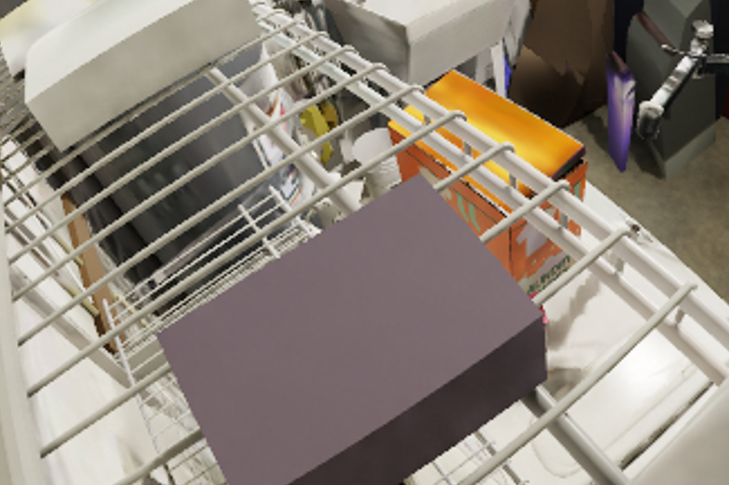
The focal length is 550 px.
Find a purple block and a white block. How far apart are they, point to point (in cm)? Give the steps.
Purple block: at (308, 385), depth ≈ 10.5 cm
White block: at (182, 23), depth ≈ 23.9 cm
Offset in the image plane ≈ 15.9 cm
Depth offset = 23.9 - 10.5 = 13.4 cm
Total distance = √(offset in the image plane² + depth offset²) = √(15.9² + 13.4²) = 20.8 cm
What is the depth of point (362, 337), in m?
0.11
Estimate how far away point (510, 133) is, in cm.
74.0
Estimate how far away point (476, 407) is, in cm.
11.2
